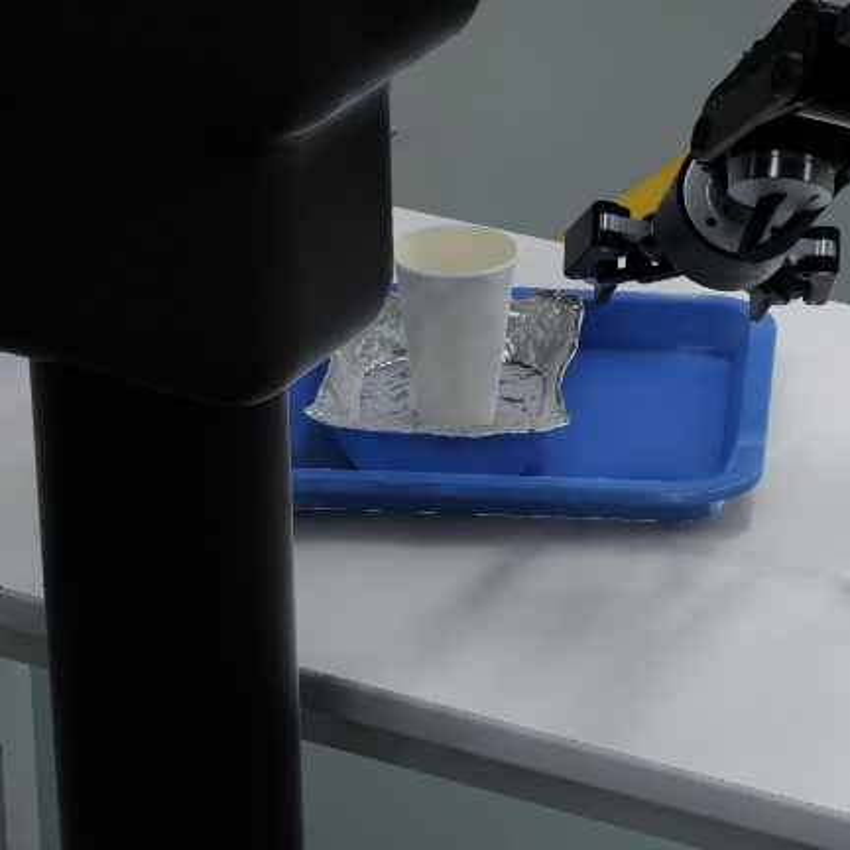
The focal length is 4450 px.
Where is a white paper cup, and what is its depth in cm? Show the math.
Position in the image: (467, 264)
Endpoints: (403, 325), (507, 325)
Size in pixels = 507 - 403 = 104 px
Actual size ≈ 6.1 cm
Depth = focal length × actual size / size in pixels = 4450 × 6.1 / 104 = 261.0 cm
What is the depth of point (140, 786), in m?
2.297
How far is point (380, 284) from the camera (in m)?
2.224
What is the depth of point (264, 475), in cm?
225.1
